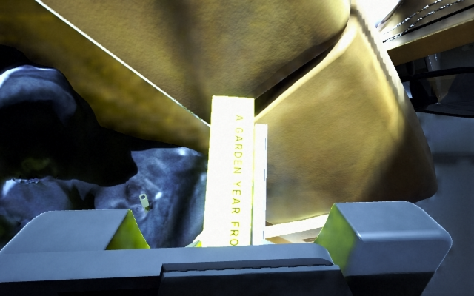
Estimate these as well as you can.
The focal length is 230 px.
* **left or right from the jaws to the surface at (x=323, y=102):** right
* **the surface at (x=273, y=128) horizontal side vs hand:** right
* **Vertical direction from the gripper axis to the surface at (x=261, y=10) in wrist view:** up
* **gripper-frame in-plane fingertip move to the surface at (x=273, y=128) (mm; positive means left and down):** (-79, 18)
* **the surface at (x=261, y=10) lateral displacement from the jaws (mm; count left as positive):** -42
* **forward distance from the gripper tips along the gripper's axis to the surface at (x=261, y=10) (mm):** 179
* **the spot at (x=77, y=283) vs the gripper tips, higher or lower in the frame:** lower
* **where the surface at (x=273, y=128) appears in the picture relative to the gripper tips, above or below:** above
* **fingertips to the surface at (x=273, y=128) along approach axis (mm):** 242
